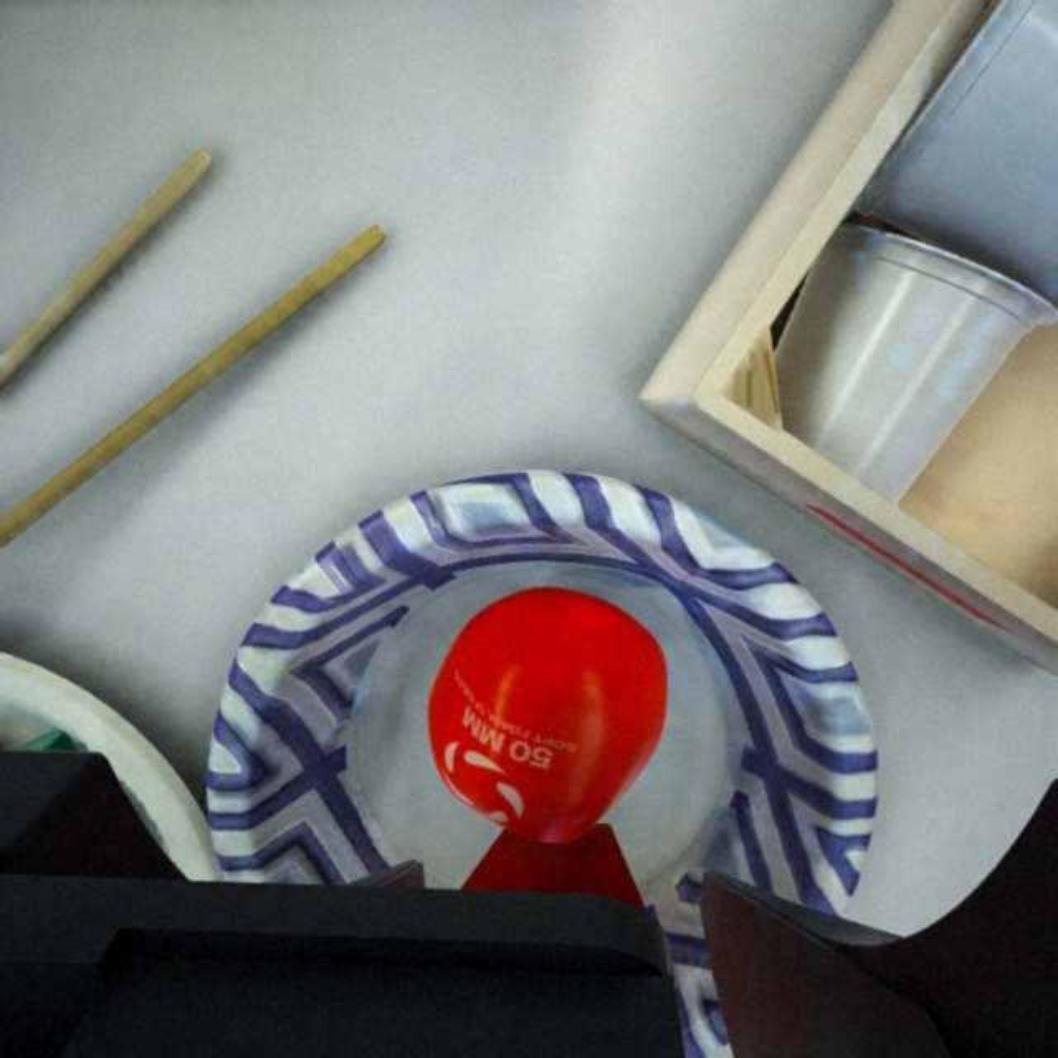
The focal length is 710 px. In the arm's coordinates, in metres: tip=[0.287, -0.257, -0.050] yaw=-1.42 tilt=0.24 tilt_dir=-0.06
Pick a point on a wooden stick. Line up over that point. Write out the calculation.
Wooden stick: pixel (113, 445)
Going straight down, the gripper lands at: (558, 842)
Error right in the image ≈ -0.105 m
Error up in the image ≈ 0.091 m
Image right, in the arm's axes = (cos(yaw), sin(yaw)) = (cos(-1.42), sin(-1.42)) = (0.150, -0.989)
Image up, in the arm's axes = (-sin(yaw), cos(yaw)) = (0.989, 0.150)
Move = error right × image right + error up × image up = -0.105 × (0.150, -0.989) + 0.091 × (0.989, 0.150) = (0.074, 0.117) m
Target = tip + move = (0.287, -0.257) + (0.074, 0.117) = (0.361, -0.140) m
Distance to move = √(0.074² + 0.117²) = 0.138 m
Lined up before the move (within 0.02 m)? 0.138 ≥ 0.02, so no
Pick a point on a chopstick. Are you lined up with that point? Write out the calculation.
Chopstick: pixel (119, 255)
Going straight down, the gripper lands at: (558, 842)
Error right in the image ≈ -0.104 m
Error up in the image ≈ 0.135 m
Image right, in the arm's axes = (cos(yaw), sin(yaw)) = (cos(-1.42), sin(-1.42)) = (0.150, -0.989)
Image up, in the arm's axes = (-sin(yaw), cos(yaw)) = (0.989, 0.150)
Move = error right × image right + error up × image up = -0.104 × (0.150, -0.989) + 0.135 × (0.989, 0.150) = (0.118, 0.123) m
Target = tip + move = (0.287, -0.257) + (0.118, 0.123) = (0.405, -0.134) m
Distance to move = √(0.118² + 0.123²) = 0.170 m
Lined up (within 0.02 m)? 0.170 ≥ 0.02, so no
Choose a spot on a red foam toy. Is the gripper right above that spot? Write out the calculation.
Red foam toy: pixel (529, 721)
Going straight down, the gripper lands at: (558, 842)
Error right in the image ≈ -0.007 m
Error up in the image ≈ 0.035 m
Image right, in the arm's axes = (cos(yaw), sin(yaw)) = (cos(-1.42), sin(-1.42)) = (0.150, -0.989)
Image up, in the arm's axes = (-sin(yaw), cos(yaw)) = (0.989, 0.150)
Move = error right × image right + error up × image up = -0.007 × (0.150, -0.989) + 0.035 × (0.989, 0.150) = (0.034, 0.012) m
Target = tip + move = (0.287, -0.257) + (0.034, 0.012) = (0.321, -0.245) m
Distance to move = √(0.034² + 0.012²) = 0.036 m
Lined up (within 0.02 m)? 0.036 ≥ 0.02, so no
